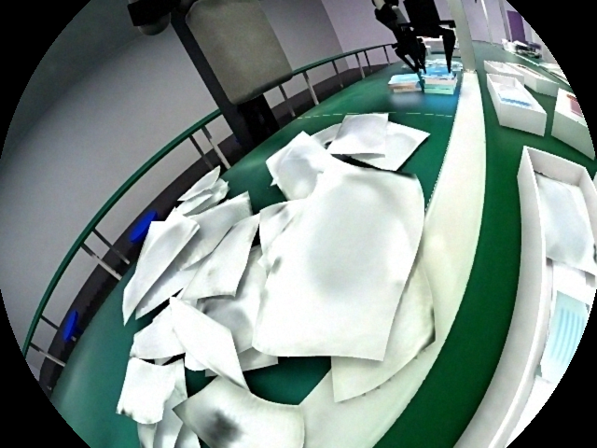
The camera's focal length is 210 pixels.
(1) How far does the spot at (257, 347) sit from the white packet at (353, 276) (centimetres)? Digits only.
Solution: 5.2
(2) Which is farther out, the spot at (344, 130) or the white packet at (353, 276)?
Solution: spot at (344, 130)
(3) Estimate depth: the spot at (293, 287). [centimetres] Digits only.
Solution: 9.0
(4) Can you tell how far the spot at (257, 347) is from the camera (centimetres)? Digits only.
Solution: 7.8
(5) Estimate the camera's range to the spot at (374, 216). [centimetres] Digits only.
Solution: 10.5
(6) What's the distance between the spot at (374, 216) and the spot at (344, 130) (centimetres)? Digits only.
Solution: 14.1
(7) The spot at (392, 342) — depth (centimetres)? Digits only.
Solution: 7.8
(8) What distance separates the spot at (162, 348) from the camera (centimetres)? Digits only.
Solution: 11.3
